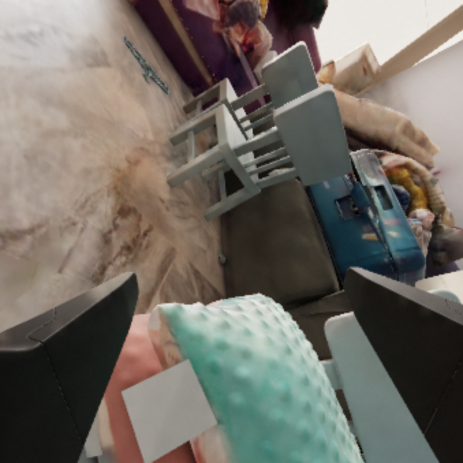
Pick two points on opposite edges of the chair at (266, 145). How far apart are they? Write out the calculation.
Physical span ≈ 66.1 cm
Endpoints: (166, 179), (342, 120)
Span in pixels = √((342 − 166)² + (179 − 120)²) = 186 px
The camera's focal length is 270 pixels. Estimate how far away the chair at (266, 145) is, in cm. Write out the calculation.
Distance = focal length × physical span ÷ span in pixels = 270 × 66.1 ÷ 186 = 96.0 cm
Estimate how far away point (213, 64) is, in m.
1.612
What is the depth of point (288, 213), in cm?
115.7
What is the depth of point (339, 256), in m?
1.013
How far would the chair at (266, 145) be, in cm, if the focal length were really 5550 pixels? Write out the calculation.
Distance = focal length × physical span ÷ span in pixels = 5550 × 66.1 ÷ 186 = 1972.3 cm
